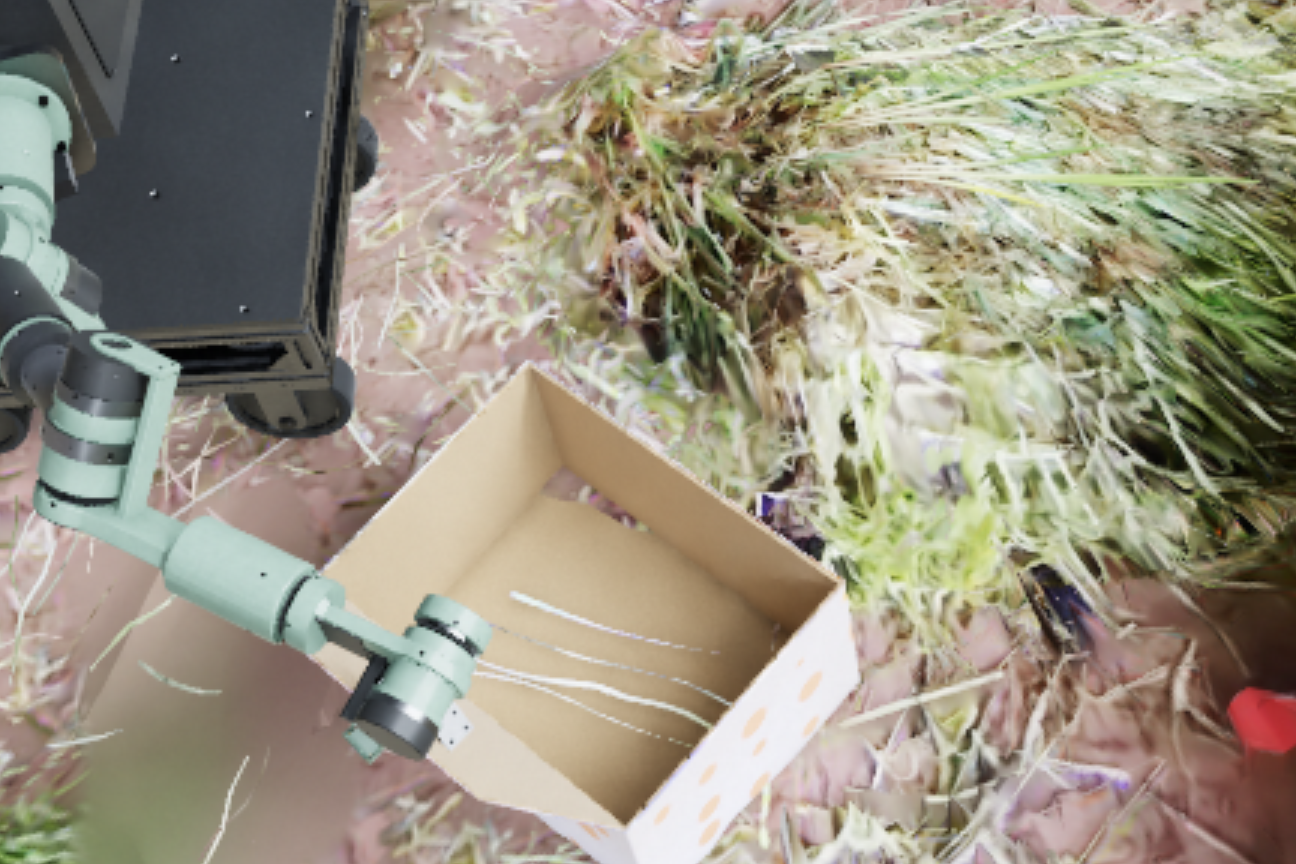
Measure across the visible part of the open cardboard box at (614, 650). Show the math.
Physical span ≈ 47.5 cm
Edges: (411, 477), (768, 782)
Span in pixels = sqrt((768 - 411)^2 + (782 - 477)^2) = 470 px
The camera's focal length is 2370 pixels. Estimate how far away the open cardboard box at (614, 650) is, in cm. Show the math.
Distance from the camera = focal length * physical span / span in pixels = 2370 * 47.5 / 470 = 239.5 cm
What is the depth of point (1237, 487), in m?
2.444
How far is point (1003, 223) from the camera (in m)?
2.542
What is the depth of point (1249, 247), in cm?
250.2
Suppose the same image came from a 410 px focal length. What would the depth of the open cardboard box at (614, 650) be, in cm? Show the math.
Distance from the camera = focal length * physical span / span in pixels = 410 * 47.5 / 470 = 41.4 cm
